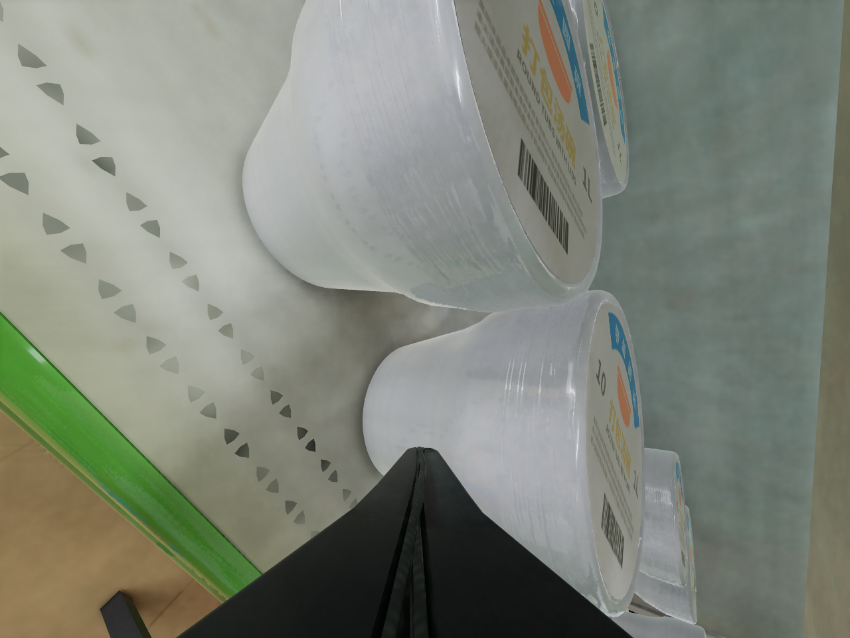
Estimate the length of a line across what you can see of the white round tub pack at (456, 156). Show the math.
Physical size ≈ 15.6 cm
Opposite edges: (246, 156), (598, 156)
Size in pixels = 598 - 246 = 352 px
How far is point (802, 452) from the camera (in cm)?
40.2
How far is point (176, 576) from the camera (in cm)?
92.3
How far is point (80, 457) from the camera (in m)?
0.123
